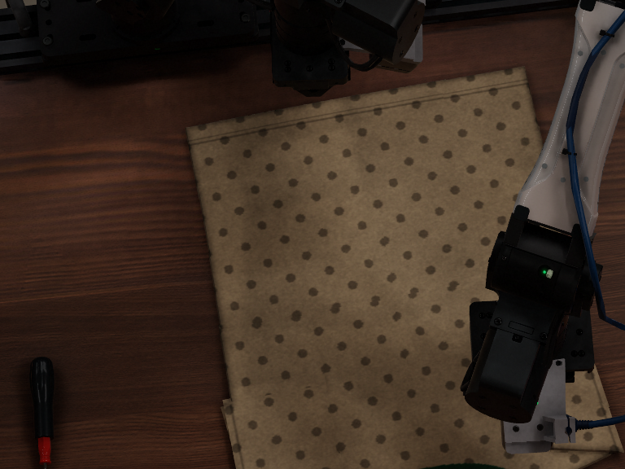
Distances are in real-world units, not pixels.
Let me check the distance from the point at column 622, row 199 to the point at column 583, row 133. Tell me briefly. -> Approximately 1.2 feet.
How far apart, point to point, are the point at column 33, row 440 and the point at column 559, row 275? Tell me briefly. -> Estimated: 1.8 feet.
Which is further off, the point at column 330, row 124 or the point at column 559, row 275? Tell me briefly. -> Probably the point at column 330, row 124.
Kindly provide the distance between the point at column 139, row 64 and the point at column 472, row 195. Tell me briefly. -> roughly 1.1 feet
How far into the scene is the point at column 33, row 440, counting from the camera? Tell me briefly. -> 7.8 feet.
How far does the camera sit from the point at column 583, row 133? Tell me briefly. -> Close to 6.8 feet.
